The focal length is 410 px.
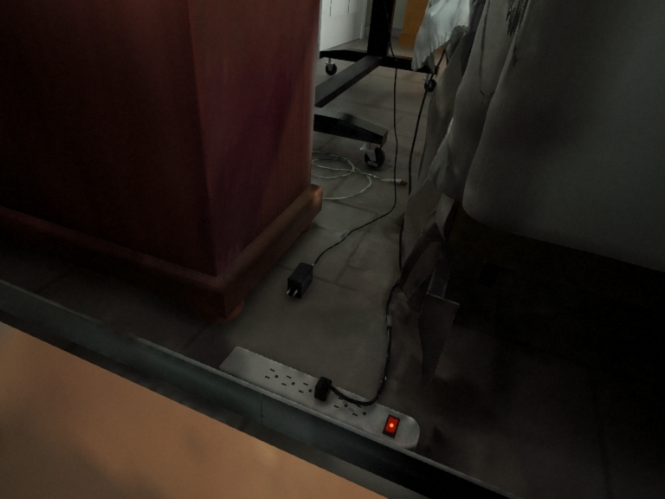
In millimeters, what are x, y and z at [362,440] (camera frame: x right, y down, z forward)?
(34, 220, 473)

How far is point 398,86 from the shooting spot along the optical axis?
2143 mm

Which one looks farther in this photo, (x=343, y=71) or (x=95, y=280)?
(x=343, y=71)

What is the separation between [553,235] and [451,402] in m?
0.333

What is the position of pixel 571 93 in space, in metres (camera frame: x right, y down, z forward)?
(0.173, -0.112, 0.296)

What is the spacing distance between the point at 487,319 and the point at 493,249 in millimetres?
244

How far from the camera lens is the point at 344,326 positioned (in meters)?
0.699

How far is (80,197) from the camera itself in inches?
24.67

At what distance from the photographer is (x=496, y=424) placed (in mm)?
568

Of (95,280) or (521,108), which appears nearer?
(521,108)

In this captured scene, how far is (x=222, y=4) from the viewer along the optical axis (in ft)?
1.497

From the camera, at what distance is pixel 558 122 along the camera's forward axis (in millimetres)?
309

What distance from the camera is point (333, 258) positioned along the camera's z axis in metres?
0.855

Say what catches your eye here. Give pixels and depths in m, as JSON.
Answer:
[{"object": "black power cord", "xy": [321, 389], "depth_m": 0.530}, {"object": "black power adapter", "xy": [298, 283], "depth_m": 0.724}, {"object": "white bed sheet", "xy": [437, 13], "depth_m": 0.692}]

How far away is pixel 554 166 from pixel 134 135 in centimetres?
47.9

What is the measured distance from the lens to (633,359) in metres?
0.690

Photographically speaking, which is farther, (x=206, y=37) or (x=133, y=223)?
(x=133, y=223)

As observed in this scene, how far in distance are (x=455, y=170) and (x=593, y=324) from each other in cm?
53.9
